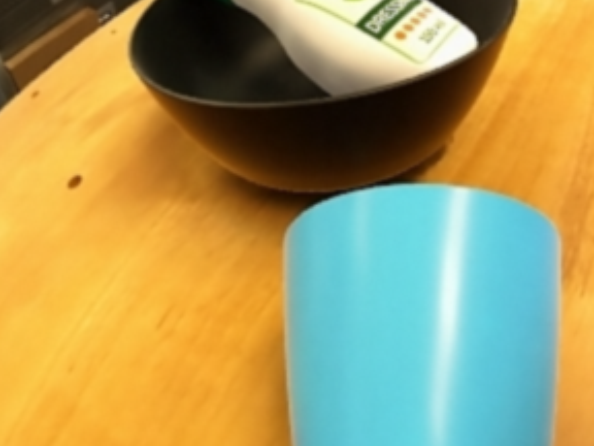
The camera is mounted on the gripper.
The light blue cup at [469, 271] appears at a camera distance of 3.5 inches.
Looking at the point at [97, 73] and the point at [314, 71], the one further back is the point at [97, 73].
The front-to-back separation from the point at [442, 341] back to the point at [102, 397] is 3.3 inches.
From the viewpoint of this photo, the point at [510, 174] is 7.5 inches away.
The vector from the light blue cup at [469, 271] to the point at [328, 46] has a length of 4.6 inches.
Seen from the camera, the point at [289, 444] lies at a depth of 5.7 inches.
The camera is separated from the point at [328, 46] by 6.8 inches.
